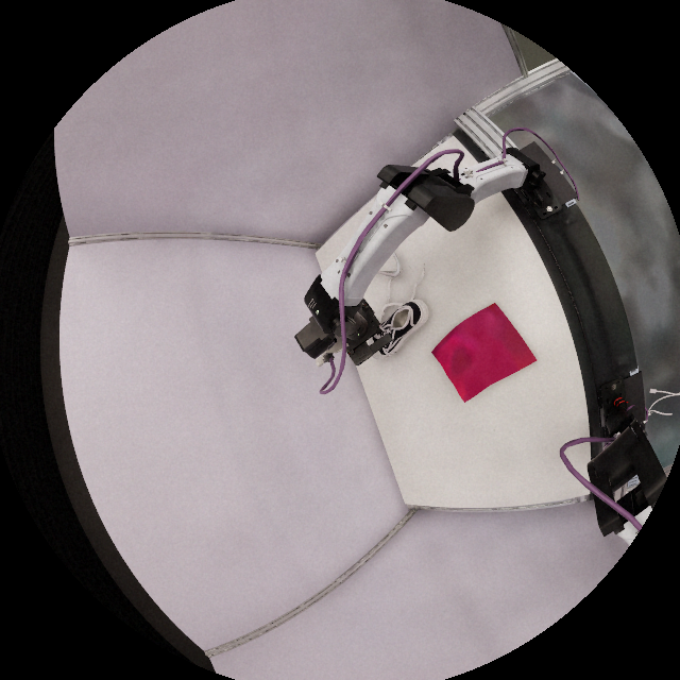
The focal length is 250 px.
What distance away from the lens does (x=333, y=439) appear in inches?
28.86

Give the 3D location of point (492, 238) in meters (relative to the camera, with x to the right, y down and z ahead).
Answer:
(0.381, -0.254, 0.494)

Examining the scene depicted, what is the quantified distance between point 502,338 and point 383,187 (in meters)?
0.460

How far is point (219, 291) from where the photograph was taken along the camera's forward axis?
2.159 ft

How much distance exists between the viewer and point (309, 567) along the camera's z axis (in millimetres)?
503

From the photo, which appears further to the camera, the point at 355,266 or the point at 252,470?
the point at 252,470

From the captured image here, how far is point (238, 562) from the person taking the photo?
15.99 inches

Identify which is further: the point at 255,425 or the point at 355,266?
the point at 255,425

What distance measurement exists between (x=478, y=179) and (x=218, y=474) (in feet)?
2.628

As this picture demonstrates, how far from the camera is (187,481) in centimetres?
43.2

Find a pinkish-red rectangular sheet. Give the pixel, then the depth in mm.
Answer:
[474,355], 563 mm

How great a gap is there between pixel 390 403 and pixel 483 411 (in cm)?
32.5

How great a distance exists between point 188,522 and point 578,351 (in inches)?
39.68

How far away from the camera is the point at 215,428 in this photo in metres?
0.528

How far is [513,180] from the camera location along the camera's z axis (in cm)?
30.1

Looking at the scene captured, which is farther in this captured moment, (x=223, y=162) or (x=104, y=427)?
(x=223, y=162)

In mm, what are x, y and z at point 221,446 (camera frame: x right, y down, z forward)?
(-295, 266, 521)

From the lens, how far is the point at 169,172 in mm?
389
